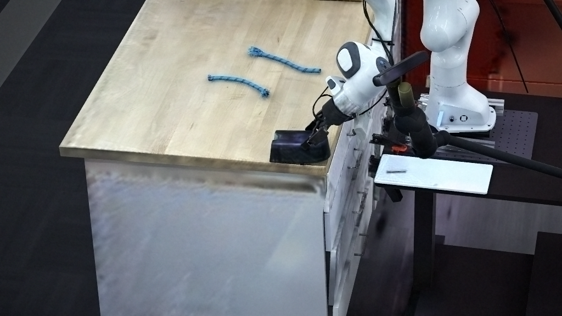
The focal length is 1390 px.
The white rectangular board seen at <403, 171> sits 13.8 feet from the camera.
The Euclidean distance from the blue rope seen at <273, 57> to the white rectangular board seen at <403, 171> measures 2.1 feet.
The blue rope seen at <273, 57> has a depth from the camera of 14.9 feet.
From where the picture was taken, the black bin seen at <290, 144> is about 13.2 feet away.
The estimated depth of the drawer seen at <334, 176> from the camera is 13.8 feet.
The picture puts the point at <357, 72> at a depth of 12.8 feet.
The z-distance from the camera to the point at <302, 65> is 14.9 feet.
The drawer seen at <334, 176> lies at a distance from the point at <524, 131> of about 2.1 feet.
